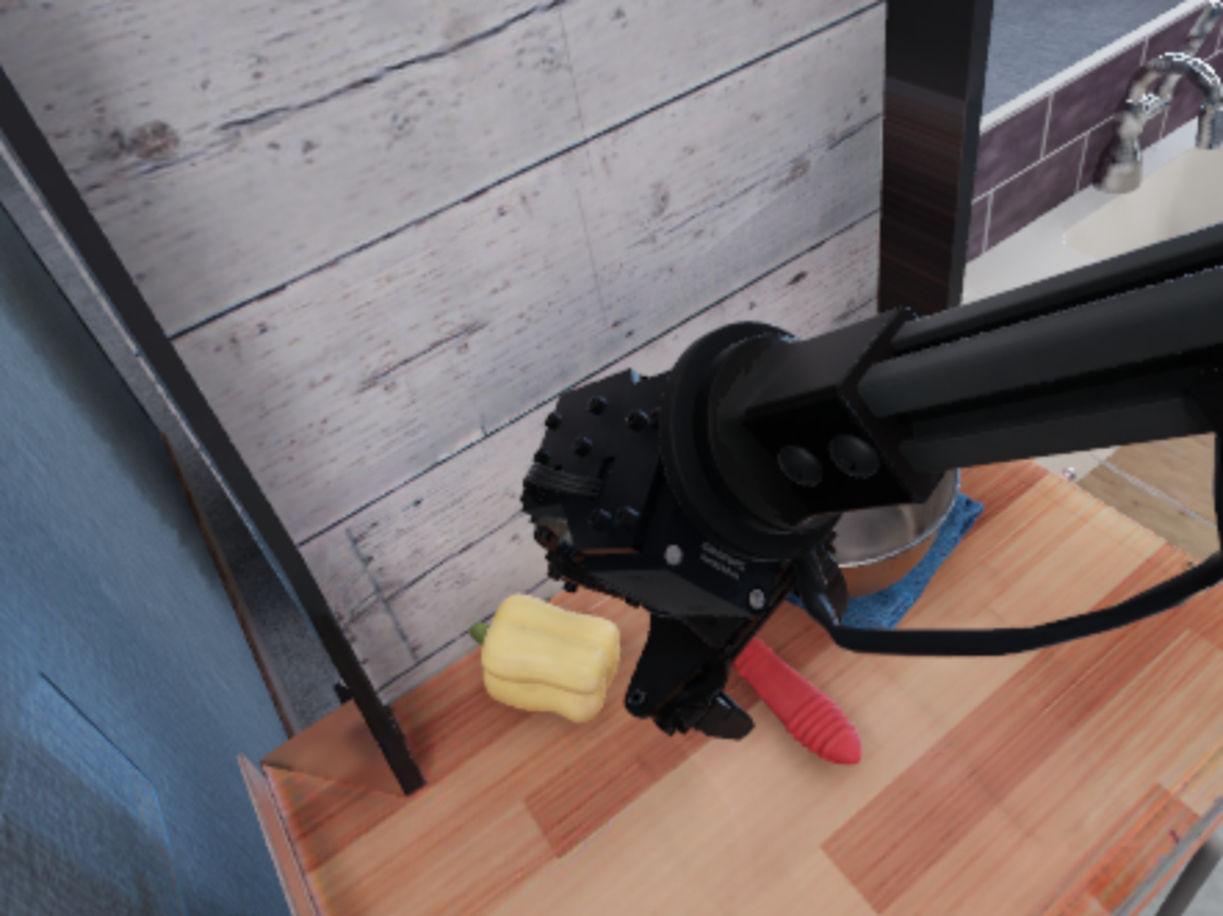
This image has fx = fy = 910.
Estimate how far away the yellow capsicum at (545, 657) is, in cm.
42.7
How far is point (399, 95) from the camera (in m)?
0.295
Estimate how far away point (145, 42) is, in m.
0.248
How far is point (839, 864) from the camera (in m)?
0.350
